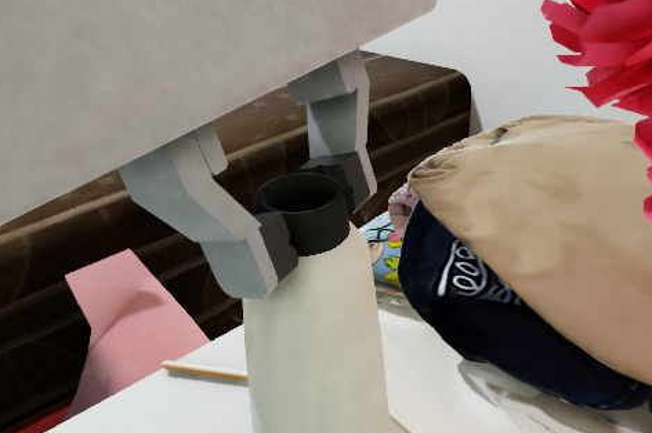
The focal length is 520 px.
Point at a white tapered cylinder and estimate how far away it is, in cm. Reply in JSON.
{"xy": [322, 363], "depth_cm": 15.2}
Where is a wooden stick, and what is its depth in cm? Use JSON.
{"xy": [180, 367], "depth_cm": 31.7}
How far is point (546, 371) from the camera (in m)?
0.256
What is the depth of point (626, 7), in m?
0.106
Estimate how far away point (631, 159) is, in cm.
31.1
